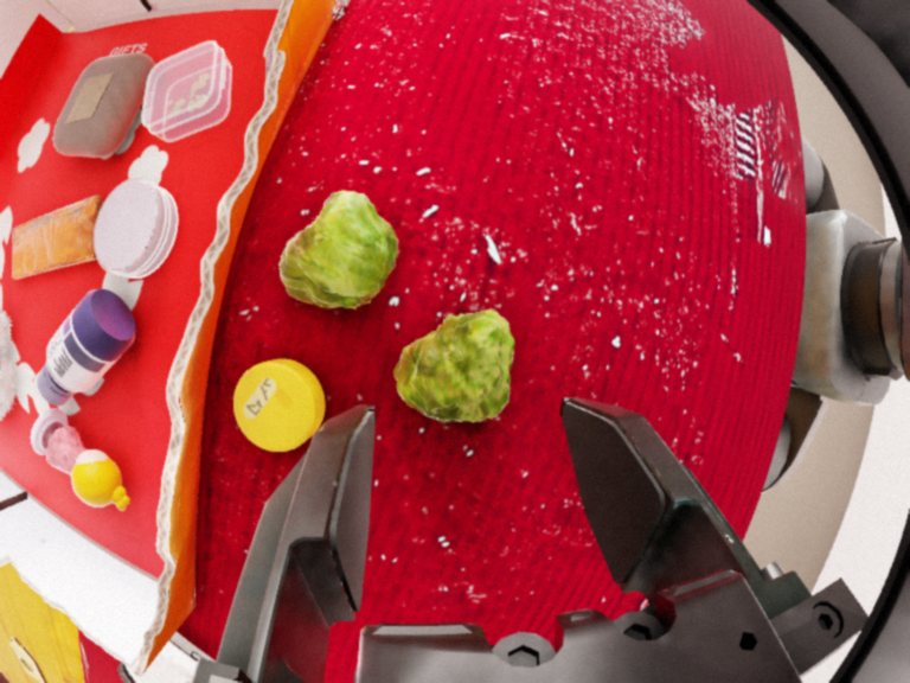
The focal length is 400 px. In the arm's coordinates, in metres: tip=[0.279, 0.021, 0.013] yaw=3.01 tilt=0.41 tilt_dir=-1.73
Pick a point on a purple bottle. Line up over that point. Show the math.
Purple bottle: pixel (114, 329)
Going straight down, the gripper lands at: (471, 405)
Error right in the picture ≈ -0.126 m
Error up in the picture ≈ 0.025 m
Picture right, in the arm's axes = (cos(yaw), sin(yaw)) = (cos(3.01), sin(3.01)) = (-0.991, 0.131)
Picture up, in the arm's axes = (-sin(yaw), cos(yaw)) = (-0.131, -0.991)
Move = error right * picture right + error up * picture up = -0.126 * (-0.991, 0.131) + 0.025 * (-0.131, -0.991) = (0.122, -0.041) m
Goal = tip + move = (0.279, 0.021) + (0.122, -0.041) = (0.401, -0.020) m
Distance to move = sqrt(0.122^2 + (-0.041)^2) = 0.129 m
Lined up already (within 0.02 m)? 0.129 >= 0.02, so no
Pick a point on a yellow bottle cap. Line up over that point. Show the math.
Yellow bottle cap: pixel (284, 390)
Going straight down, the gripper lands at: (471, 405)
Error right in the picture ≈ -0.059 m
Error up in the picture ≈ 0.003 m
Picture right, in the arm's axes = (cos(yaw), sin(yaw)) = (cos(3.01), sin(3.01)) = (-0.991, 0.131)
Picture up, in the arm's axes = (-sin(yaw), cos(yaw)) = (-0.131, -0.991)
Move = error right * picture right + error up * picture up = -0.059 * (-0.991, 0.131) + 0.003 * (-0.131, -0.991) = (0.058, -0.011) m
Goal = tip + move = (0.279, 0.021) + (0.058, -0.011) = (0.337, 0.010) m
Distance to move = sqrt(0.058^2 + (-0.011)^2) = 0.059 m
Lined up already (within 0.02 m)? 0.059 >= 0.02, so no
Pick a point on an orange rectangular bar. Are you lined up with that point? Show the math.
Orange rectangular bar: pixel (63, 243)
Going straight down, the gripper lands at: (471, 405)
Error right in the picture ≈ -0.178 m
Error up in the picture ≈ 0.064 m
Picture right, in the arm's axes = (cos(yaw), sin(yaw)) = (cos(3.01), sin(3.01)) = (-0.991, 0.131)
Picture up, in the arm's axes = (-sin(yaw), cos(yaw)) = (-0.131, -0.991)
Move = error right * picture right + error up * picture up = -0.178 * (-0.991, 0.131) + 0.064 * (-0.131, -0.991) = (0.168, -0.087) m
Goal = tip + move = (0.279, 0.021) + (0.168, -0.087) = (0.447, -0.066) m
Distance to move = sqrt(0.168^2 + (-0.087)^2) = 0.189 m
Lined up (within 0.02 m)? 0.189 >= 0.02, so no
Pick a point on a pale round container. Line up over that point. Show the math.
Pale round container: pixel (121, 221)
Going straight down, the gripper lands at: (471, 405)
Error right in the picture ≈ -0.129 m
Error up in the picture ≈ 0.066 m
Picture right, in the arm's axes = (cos(yaw), sin(yaw)) = (cos(3.01), sin(3.01)) = (-0.991, 0.131)
Picture up, in the arm's axes = (-sin(yaw), cos(yaw)) = (-0.131, -0.991)
Move = error right * picture right + error up * picture up = -0.129 * (-0.991, 0.131) + 0.066 * (-0.131, -0.991) = (0.119, -0.082) m
Goal = tip + move = (0.279, 0.021) + (0.119, -0.082) = (0.398, -0.061) m
Distance to move = sqrt(0.119^2 + (-0.082)^2) = 0.145 m
Lined up already (within 0.02 m)? 0.145 >= 0.02, so no
